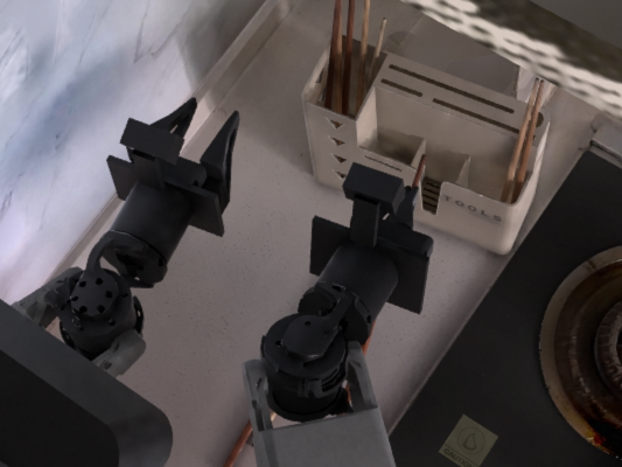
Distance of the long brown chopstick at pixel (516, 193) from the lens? 126 centimeters
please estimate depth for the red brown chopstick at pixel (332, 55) 125 centimeters
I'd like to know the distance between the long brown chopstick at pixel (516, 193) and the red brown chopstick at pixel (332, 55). 22 centimeters
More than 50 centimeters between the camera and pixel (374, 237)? yes
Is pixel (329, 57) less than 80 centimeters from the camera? no
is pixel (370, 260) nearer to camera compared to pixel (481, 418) yes
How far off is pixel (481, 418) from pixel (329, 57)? 38 centimeters
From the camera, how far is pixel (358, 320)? 103 centimeters
